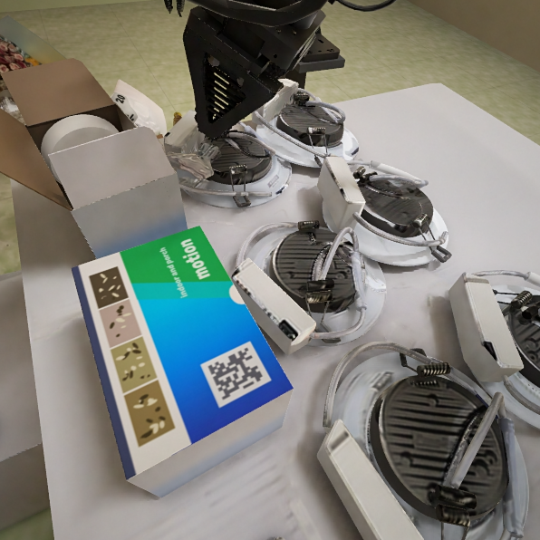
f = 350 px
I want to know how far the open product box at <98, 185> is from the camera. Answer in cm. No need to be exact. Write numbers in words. Twenty-three centimetres.
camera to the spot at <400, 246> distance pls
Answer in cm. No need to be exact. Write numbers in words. Thirty centimetres.
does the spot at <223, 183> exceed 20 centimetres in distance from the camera Yes.
